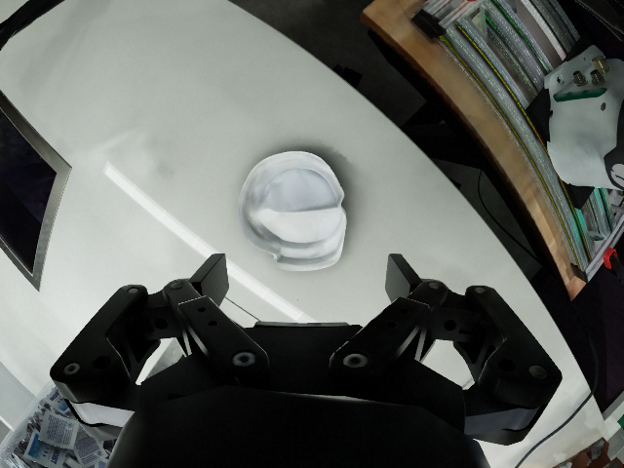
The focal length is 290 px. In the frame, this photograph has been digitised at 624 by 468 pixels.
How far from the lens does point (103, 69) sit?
0.180 meters

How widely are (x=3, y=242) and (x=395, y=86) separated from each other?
1.174 m

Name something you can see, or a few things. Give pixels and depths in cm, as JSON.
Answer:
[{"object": "crumpled white cup", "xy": [304, 206], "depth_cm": 20.5}]

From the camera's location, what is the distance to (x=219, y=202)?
0.222 m

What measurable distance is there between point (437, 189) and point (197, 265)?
0.702 ft

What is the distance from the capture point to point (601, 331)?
71.0cm

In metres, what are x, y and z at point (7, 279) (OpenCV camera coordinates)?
(-0.436, 0.065, 0.245)

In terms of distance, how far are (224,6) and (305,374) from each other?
0.810 ft

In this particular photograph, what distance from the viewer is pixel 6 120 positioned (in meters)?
0.294

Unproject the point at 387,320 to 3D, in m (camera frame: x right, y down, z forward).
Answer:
(0.021, 0.024, 0.077)

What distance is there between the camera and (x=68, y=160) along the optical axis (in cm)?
20.3

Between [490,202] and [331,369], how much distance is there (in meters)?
1.320

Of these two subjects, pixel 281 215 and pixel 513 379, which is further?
pixel 281 215

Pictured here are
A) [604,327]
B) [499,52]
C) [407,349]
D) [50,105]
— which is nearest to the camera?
[407,349]

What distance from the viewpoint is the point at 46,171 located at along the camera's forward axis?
49.5 centimetres

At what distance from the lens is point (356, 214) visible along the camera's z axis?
22.7cm

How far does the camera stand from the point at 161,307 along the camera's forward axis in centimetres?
9.9

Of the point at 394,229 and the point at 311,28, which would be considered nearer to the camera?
the point at 394,229
